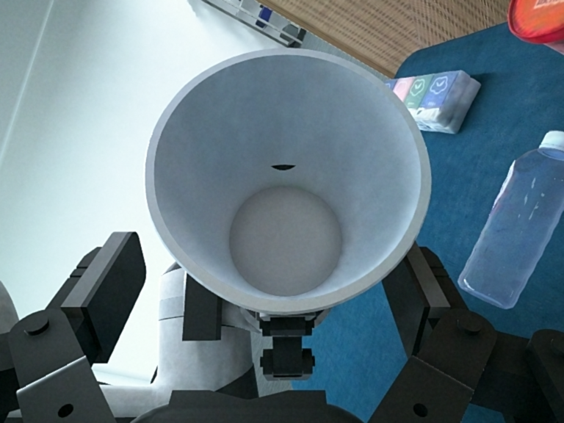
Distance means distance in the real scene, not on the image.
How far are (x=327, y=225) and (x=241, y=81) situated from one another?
84 mm

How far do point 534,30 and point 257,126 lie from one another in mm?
336

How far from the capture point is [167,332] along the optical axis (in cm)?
36.1

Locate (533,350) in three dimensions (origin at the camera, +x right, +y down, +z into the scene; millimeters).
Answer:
(55, 31, 82)

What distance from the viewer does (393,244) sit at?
0.302 feet

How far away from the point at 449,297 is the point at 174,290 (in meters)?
0.311

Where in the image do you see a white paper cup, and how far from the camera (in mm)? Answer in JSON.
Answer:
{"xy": [251, 99], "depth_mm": 121}

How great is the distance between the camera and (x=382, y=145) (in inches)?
4.52

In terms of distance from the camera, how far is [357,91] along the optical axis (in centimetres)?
11.0

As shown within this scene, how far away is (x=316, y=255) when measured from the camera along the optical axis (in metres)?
0.170

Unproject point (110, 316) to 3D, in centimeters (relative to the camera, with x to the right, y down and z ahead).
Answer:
(-4.9, 3.0, 10.7)

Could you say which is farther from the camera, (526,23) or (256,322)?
(526,23)

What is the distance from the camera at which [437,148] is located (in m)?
0.583

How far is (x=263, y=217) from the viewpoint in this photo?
6.94 inches

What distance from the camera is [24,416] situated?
64 mm

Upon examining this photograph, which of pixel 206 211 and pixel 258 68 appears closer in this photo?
pixel 258 68

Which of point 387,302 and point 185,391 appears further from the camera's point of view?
point 387,302

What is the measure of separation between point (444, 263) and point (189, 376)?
34.4 cm

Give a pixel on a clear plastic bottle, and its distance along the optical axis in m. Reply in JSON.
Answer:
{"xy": [517, 255], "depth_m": 0.355}
